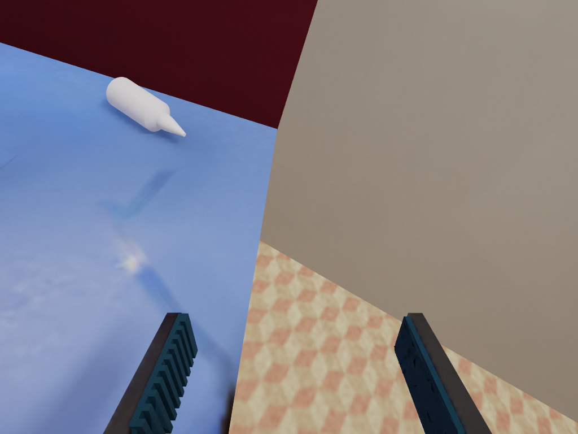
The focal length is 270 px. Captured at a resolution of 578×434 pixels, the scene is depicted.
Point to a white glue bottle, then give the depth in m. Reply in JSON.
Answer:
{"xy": [152, 113], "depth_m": 0.276}

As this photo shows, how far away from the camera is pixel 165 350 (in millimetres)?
97

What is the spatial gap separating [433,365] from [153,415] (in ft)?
0.303

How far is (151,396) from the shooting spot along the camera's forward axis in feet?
0.273

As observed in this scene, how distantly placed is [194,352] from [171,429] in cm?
2.8

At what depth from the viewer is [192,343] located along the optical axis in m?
0.116

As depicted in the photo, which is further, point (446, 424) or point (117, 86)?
point (117, 86)

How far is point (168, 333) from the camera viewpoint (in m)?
0.103

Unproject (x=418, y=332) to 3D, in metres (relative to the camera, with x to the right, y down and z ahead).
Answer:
(0.050, 0.044, 0.103)

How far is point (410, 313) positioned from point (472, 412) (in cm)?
3.6

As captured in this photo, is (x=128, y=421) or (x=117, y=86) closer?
(x=128, y=421)

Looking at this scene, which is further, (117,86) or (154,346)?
(117,86)

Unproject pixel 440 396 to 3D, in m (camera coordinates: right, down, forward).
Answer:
(0.048, 0.056, 0.085)

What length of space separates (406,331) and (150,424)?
0.309 feet

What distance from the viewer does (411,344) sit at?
0.103 meters

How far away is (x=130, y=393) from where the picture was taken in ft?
0.275

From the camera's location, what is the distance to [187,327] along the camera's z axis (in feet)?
0.360

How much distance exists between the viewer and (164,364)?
0.309 feet
